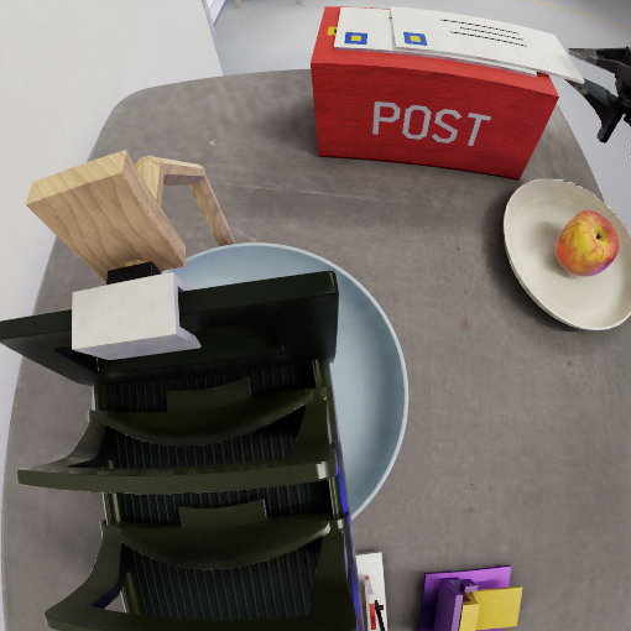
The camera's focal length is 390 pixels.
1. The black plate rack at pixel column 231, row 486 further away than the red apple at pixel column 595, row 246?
No
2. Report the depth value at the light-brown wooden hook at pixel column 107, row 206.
About 8.6 centimetres
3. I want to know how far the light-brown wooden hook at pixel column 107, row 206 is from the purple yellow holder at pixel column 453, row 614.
About 33.7 centimetres
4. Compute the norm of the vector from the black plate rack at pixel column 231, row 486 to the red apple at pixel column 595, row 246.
About 40.3 centimetres
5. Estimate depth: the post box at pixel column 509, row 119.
About 35.1 centimetres
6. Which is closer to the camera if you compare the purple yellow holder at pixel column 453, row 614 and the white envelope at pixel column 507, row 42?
The purple yellow holder
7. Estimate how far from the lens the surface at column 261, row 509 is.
About 14.6 centimetres
